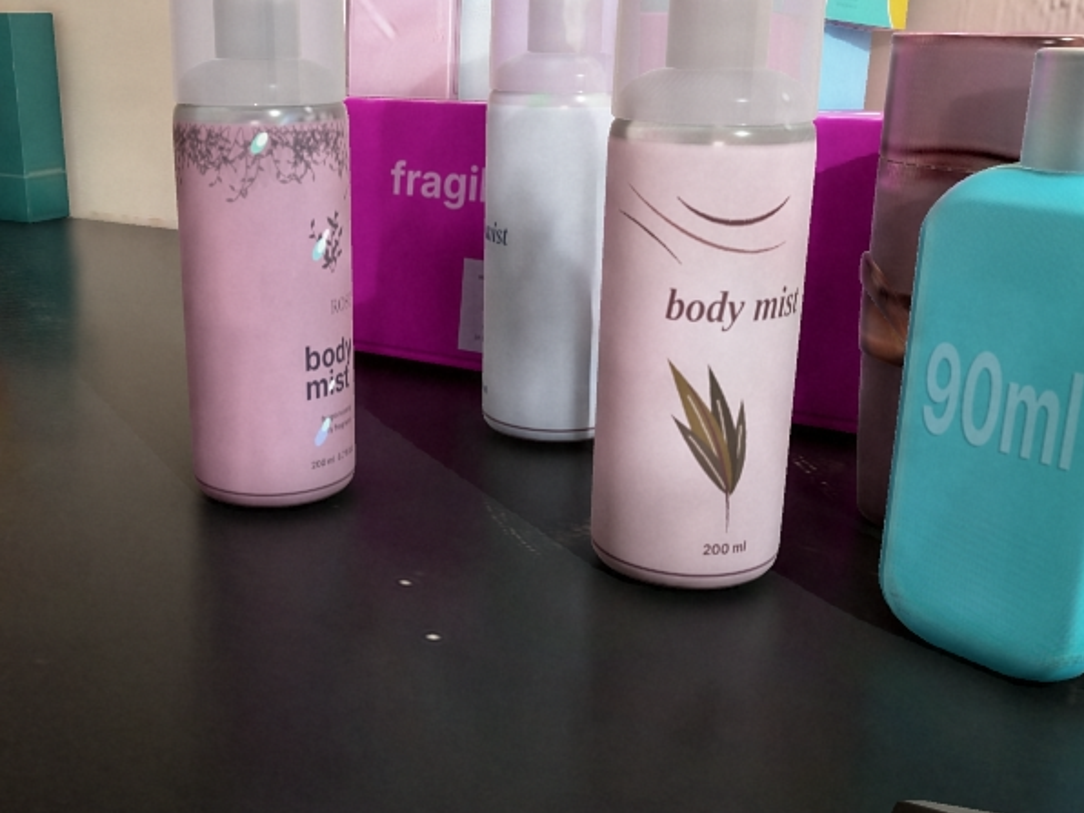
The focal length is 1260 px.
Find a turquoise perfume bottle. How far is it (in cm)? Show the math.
Pixel: (1057, 537)
Endpoints: (985, 665), (1081, 172)
Size in pixels = sqrt((1081 - 985)^2 + (665 - 172)^2) = 502 px
Physical size: about 11.2 cm
Distance = focal length * physical size / size in pixels = 1260 * 11.2 / 502 = 28.1 cm
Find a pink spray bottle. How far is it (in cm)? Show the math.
Pixel: (257, 388)
Endpoints: (260, 105), (268, 507)
Size in pixels = sqrt((268 - 260)^2 + (507 - 105)^2) = 402 px
Physical size: about 11.9 cm
Distance = focal length * physical size / size in pixels = 1260 * 11.9 / 402 = 37.3 cm
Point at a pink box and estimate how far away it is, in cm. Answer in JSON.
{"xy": [415, 42], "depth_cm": 51.7}
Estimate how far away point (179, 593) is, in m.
0.33
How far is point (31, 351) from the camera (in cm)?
56.4
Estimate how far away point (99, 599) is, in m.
0.33
